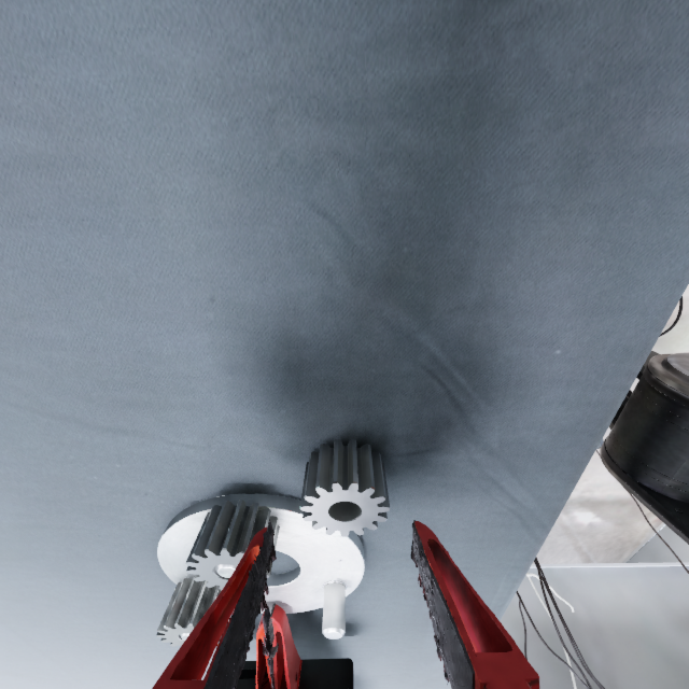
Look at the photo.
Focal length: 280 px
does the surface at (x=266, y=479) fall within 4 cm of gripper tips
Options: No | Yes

No

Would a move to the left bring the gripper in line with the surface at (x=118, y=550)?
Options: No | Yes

Yes

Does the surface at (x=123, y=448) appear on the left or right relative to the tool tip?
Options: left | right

left

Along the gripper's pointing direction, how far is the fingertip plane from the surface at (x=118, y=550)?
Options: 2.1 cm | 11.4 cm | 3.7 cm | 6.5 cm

6.5 cm

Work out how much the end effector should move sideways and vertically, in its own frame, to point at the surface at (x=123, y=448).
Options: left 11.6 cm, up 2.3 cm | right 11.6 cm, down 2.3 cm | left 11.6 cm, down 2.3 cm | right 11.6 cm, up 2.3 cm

left 11.6 cm, up 2.3 cm

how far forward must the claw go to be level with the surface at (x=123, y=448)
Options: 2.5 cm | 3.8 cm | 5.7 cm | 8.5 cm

2.5 cm

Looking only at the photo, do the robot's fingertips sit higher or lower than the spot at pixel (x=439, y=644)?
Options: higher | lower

higher

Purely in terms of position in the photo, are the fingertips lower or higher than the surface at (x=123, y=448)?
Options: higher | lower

lower

